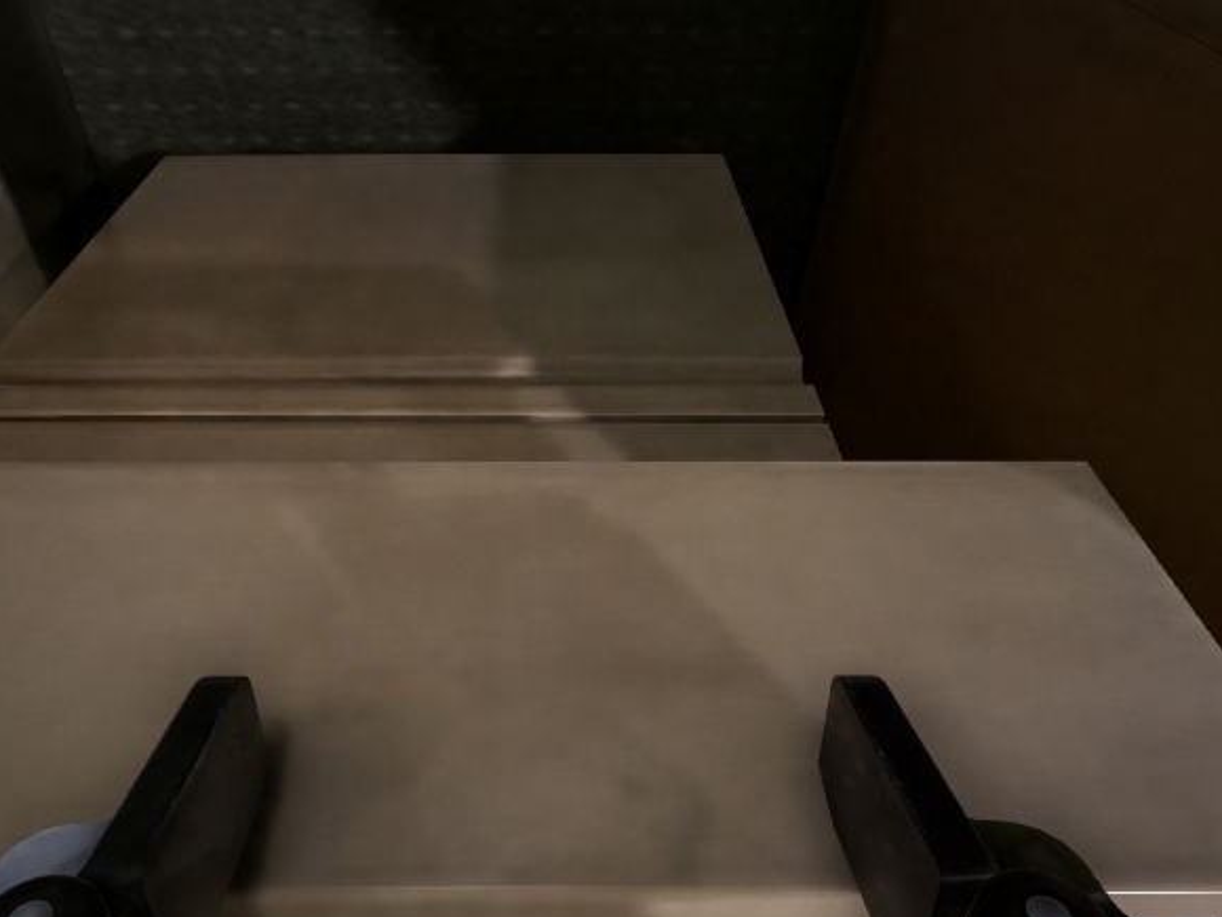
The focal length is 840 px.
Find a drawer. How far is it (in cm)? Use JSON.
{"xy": [553, 321], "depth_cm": 41.6}
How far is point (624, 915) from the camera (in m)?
0.118
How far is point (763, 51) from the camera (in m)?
0.617
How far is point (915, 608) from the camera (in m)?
0.155
